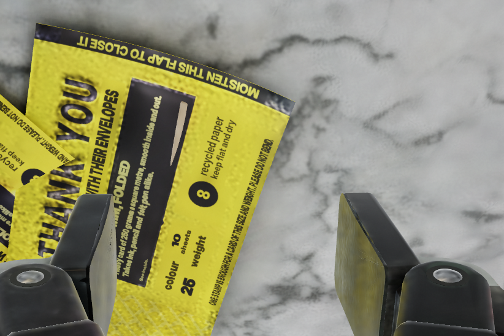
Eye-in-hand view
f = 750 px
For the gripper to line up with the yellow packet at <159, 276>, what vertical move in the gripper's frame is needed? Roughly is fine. 0.09 m down in the wrist view.
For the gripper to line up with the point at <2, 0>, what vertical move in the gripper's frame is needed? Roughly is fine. 0.03 m up in the wrist view.
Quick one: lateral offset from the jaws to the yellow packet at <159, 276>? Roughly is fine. My estimate is 0.02 m to the left.
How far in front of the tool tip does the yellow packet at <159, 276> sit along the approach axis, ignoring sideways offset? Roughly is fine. Around 0.17 m forward.
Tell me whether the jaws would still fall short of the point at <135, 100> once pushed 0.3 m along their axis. No.
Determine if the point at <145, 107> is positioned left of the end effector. Yes.
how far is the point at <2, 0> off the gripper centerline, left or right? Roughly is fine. It comes to 0.08 m to the left.
